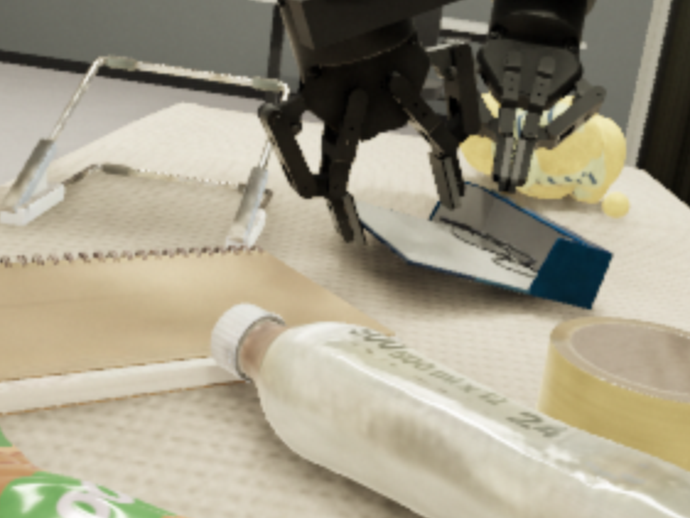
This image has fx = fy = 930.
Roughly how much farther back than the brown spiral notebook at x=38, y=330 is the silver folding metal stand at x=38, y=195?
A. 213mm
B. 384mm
A
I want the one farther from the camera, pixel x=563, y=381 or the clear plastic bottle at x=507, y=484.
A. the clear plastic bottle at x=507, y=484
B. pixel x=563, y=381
B
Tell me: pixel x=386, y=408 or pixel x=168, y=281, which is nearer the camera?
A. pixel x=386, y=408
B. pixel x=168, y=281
A
